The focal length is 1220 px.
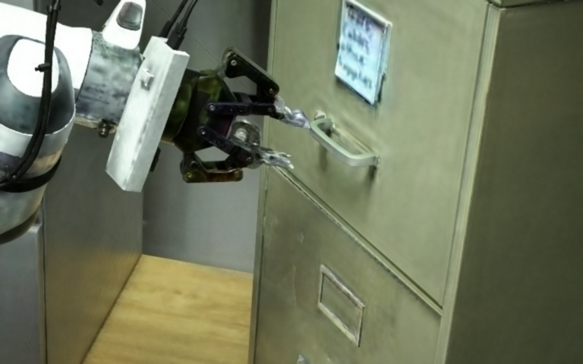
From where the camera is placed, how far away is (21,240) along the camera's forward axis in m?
1.486

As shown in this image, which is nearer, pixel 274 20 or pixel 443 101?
pixel 443 101

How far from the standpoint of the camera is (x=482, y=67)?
1032 millimetres

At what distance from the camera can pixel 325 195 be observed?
1309 millimetres

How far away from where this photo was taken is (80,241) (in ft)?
5.463

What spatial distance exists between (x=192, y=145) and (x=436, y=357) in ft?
1.021

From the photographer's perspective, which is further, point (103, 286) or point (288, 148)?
point (103, 286)

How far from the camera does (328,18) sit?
1237 mm

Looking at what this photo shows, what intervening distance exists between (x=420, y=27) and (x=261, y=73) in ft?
0.521

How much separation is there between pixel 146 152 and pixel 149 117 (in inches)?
1.32

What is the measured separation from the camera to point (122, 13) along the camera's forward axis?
3.717 feet

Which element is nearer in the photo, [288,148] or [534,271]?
[534,271]

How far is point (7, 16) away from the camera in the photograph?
107.4 cm

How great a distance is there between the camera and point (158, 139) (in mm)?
1070

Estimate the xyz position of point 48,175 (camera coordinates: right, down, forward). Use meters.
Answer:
(-0.210, -0.006, 1.054)

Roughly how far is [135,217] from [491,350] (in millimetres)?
894

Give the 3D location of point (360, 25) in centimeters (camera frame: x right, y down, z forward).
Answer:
(6.7, -15.2, 118.1)
